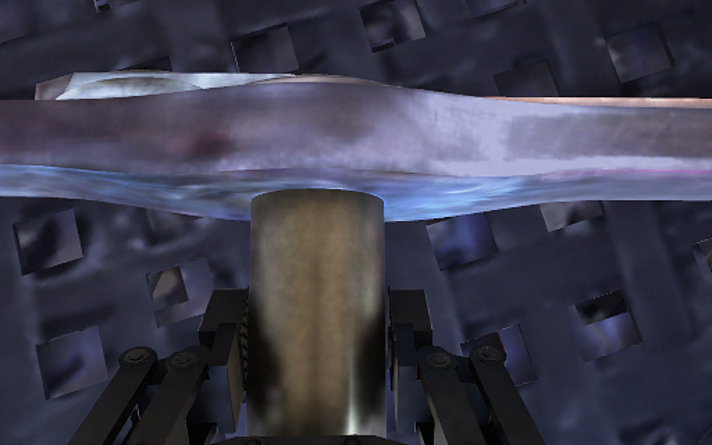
- which farther point 175,130 vs point 249,2: point 249,2
- camera depth of point 374,323: 6.2 inches
- point 295,149 camera depth: 5.6 inches
